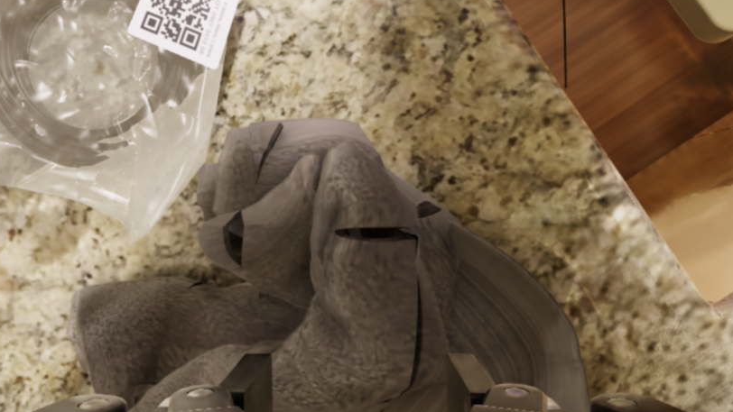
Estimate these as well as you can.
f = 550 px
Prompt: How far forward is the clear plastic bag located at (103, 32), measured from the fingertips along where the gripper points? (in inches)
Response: About 6.6 inches

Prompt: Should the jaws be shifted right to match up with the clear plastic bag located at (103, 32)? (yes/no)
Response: No

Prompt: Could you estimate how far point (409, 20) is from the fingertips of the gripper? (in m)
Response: About 0.247 meters

